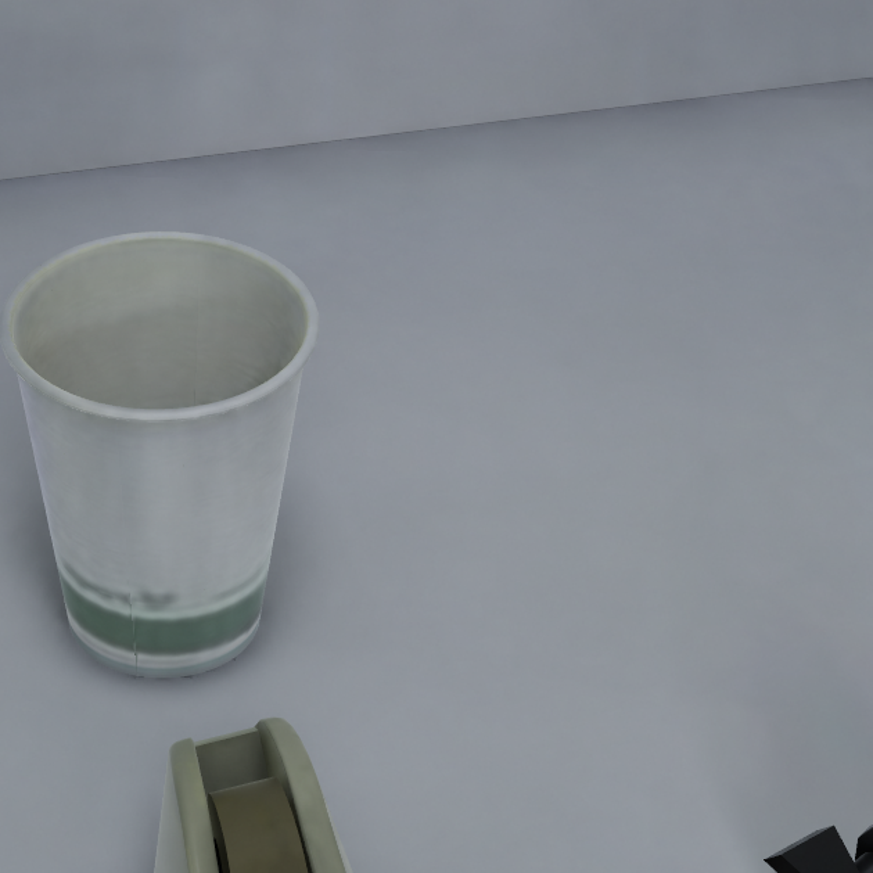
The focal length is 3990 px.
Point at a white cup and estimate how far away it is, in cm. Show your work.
Pixel: (182, 481)
Edges: (90, 656), (178, 231)
Size in the image = √((178 − 90)² + (656 − 231)²) = 434 px
Actual size ≈ 12.6 cm
Distance = focal length × actual size ÷ size in the image = 3990 × 12.6 ÷ 434 = 115.8 cm
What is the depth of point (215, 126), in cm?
138.0
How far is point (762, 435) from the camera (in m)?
1.259
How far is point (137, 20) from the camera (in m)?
1.348
